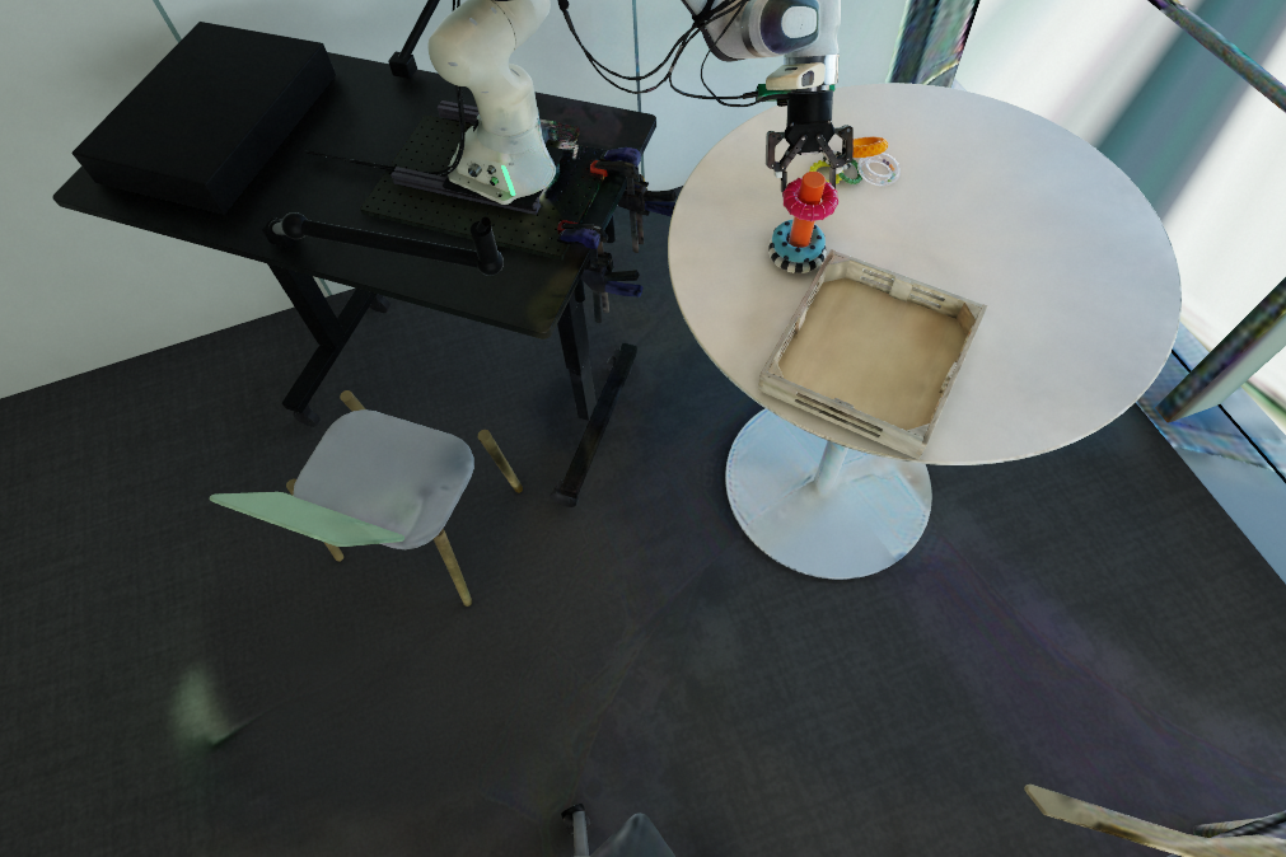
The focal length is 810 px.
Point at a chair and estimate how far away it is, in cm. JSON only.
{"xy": [407, 500], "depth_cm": 201.3}
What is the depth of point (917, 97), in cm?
172.6
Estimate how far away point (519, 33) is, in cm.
138.0
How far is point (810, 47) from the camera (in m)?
1.296
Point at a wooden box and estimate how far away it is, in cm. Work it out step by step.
Location: (907, 366)
Edge pixels: (794, 314), (953, 383)
Span in pixels = √((953 − 794)² + (383 − 314)²) = 173 px
Actual span ≈ 27.9 cm
Depth = focal length × actual span ÷ span in pixels = 810 × 27.9 ÷ 173 = 130.6 cm
